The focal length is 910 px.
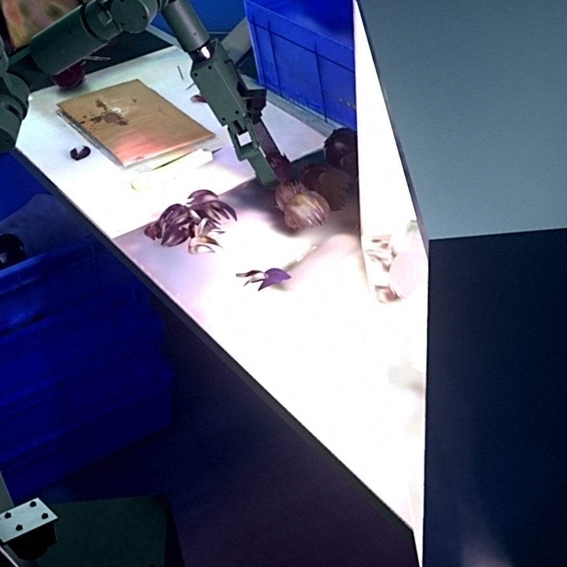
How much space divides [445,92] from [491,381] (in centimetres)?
26.5

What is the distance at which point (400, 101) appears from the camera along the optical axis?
802mm

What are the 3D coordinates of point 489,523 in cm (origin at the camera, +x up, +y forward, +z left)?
(-21.5, 81.7, -18.5)

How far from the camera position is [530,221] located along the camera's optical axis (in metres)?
0.638

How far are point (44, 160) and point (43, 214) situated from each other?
1.650ft

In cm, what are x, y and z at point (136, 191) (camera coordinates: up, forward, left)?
(15.1, 148.4, 24.0)

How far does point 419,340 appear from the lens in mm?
1027

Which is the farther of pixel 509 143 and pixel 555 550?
pixel 555 550

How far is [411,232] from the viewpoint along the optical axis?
118.2cm

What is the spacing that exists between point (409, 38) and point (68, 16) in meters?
0.578

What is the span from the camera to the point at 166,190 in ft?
4.849

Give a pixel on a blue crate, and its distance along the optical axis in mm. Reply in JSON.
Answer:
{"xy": [35, 471], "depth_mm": 1950}

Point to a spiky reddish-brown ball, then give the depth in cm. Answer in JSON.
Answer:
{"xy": [297, 211], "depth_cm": 131.3}

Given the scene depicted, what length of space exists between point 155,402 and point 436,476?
133.4 cm

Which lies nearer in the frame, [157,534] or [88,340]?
[157,534]

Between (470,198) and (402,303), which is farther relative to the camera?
(402,303)

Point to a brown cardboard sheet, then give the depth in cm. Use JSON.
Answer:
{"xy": [105, 116], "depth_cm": 168.5}

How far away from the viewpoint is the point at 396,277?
1139 millimetres

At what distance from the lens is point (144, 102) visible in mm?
1727

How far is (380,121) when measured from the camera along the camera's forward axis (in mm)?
1193
